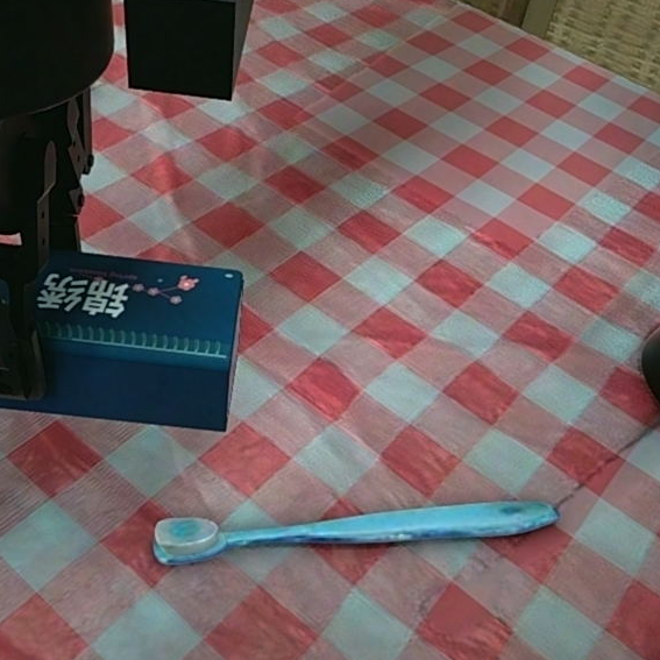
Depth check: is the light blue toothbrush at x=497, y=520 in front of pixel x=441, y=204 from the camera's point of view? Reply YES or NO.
YES
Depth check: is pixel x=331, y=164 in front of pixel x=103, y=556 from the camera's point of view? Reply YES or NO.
NO
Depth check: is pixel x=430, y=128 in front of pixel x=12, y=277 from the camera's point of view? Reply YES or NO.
NO
